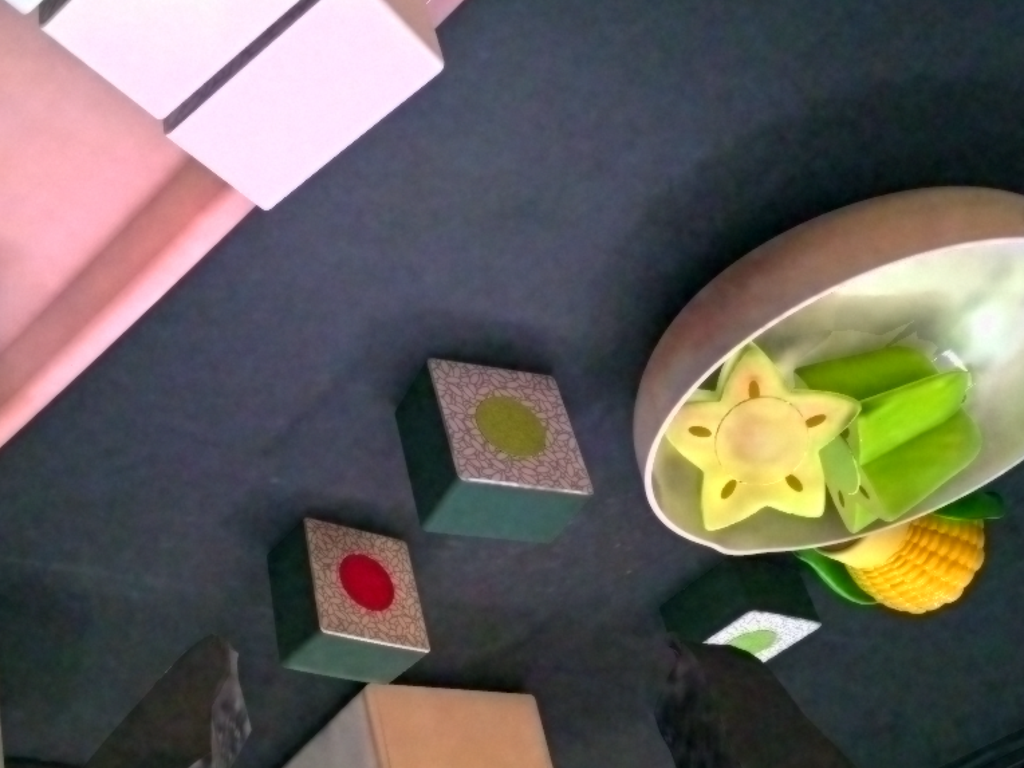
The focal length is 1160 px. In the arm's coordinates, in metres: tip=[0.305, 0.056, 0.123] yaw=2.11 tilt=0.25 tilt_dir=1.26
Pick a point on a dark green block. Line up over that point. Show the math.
Dark green block: pixel (459, 453)
Where the gripper would land: (307, 18)
Error right in the picture ≈ 0.025 m
Error up in the picture ≈ -0.094 m
Picture right, in the arm's axes = (cos(yaw), sin(yaw)) = (cos(2.11), sin(2.11)) = (-0.513, 0.858)
Picture up, in the arm's axes = (-sin(yaw), cos(yaw)) = (-0.858, -0.513)
Move = error right · picture right + error up · picture up = 0.025 · (-0.513, 0.858) + (-0.094) · (-0.858, -0.513) = (0.068, 0.070) m
New position = tip + move = (0.305, 0.056) + (0.068, 0.070) = (0.373, 0.126) m
Distance to move = √(0.068² + 0.070²) = 0.098 m
Already lined up (within 0.02 m)? 0.098 ≥ 0.02, so no
